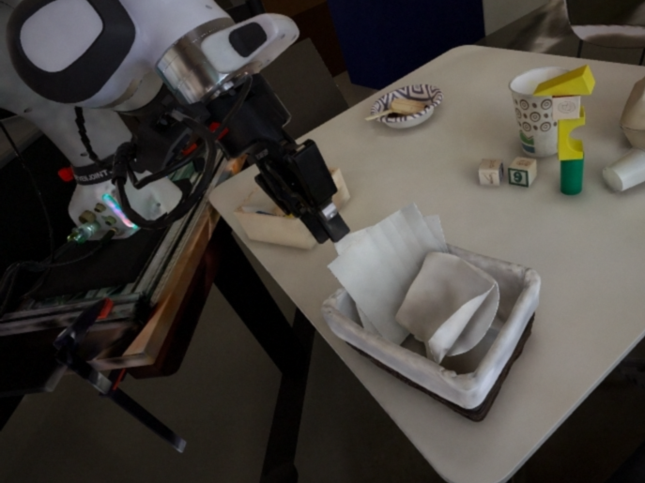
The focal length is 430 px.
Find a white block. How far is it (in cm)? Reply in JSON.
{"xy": [559, 112], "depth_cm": 51.7}
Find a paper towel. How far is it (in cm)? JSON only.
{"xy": [457, 305], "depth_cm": 41.0}
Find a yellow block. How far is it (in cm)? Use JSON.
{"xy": [565, 86], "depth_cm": 49.6}
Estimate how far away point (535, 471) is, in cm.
99.6
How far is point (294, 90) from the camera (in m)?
1.365
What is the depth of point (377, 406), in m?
1.220
